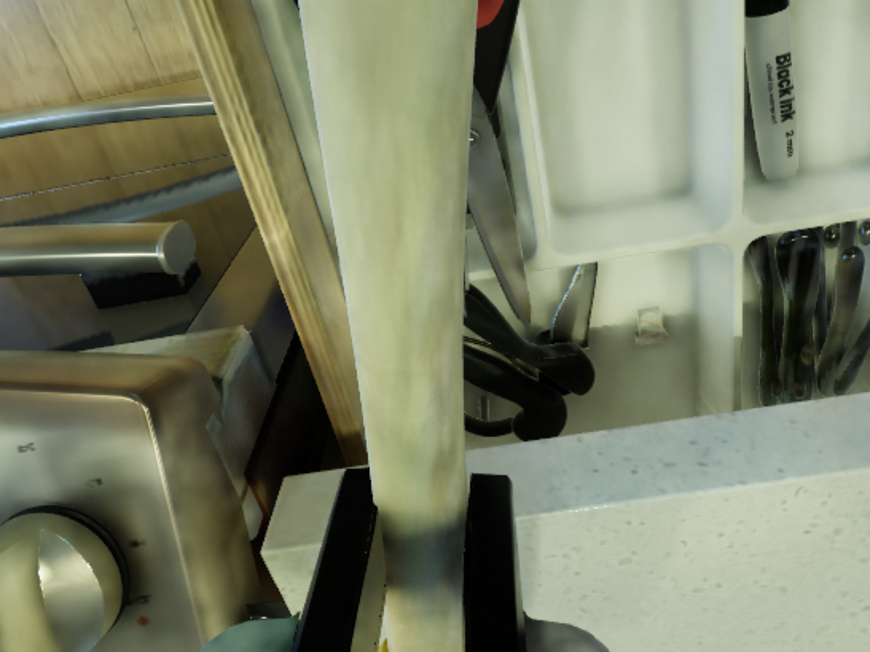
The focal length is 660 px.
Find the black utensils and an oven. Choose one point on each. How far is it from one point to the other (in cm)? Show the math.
Black utensils: pixel (536, 420), depth ≈ 36.2 cm
Oven: pixel (156, 128), depth ≈ 75.7 cm
Gap across the image ≈ 46.1 cm
Depth gap = 75.7 − 36.2 = 39.5 cm
Straight-line distance = √(gap across the image² + depth gap²) = √(46.1² + 39.5²) = 60.7 cm
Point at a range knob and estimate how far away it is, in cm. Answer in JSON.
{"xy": [61, 563], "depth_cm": 21.2}
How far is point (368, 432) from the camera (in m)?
0.089
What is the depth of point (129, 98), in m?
0.620
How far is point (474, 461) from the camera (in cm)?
26.5
